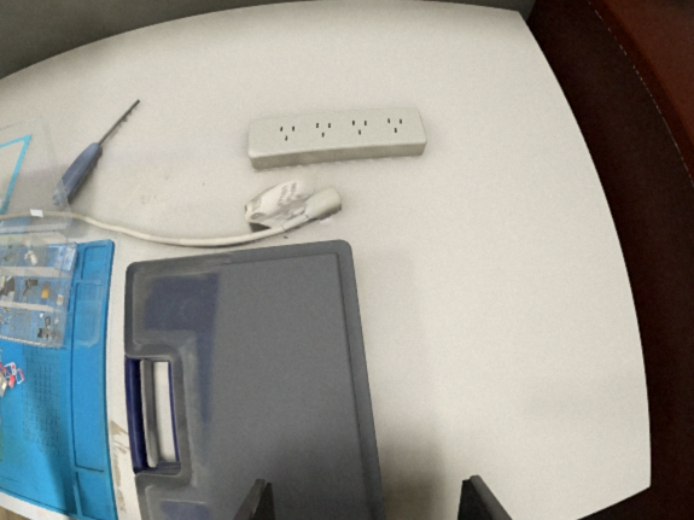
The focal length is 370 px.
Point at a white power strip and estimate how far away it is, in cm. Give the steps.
Pixel: (325, 134)
Edge pixels: (248, 144), (424, 129)
Apparent size = √((424 − 248)² + (144 − 129)²) = 177 px
Real size ≈ 17.7 cm
Depth = focal length × real size ÷ apparent size = 370 × 17.7 ÷ 177 = 37.0 cm
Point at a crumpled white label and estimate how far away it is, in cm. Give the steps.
Pixel: (287, 208)
Edge pixels: (246, 219), (313, 190)
Apparent size = √((313 − 246)² + (219 − 190)²) = 73 px
Real size ≈ 7.1 cm
Depth = focal length × real size ÷ apparent size = 370 × 7.1 ÷ 73 = 36.0 cm
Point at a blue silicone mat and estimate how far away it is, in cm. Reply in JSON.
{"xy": [34, 433], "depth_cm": 26.4}
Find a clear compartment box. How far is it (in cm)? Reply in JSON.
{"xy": [41, 263], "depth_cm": 30.5}
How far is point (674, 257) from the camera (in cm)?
28.8
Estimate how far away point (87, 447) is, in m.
0.27
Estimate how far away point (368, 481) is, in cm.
22.8
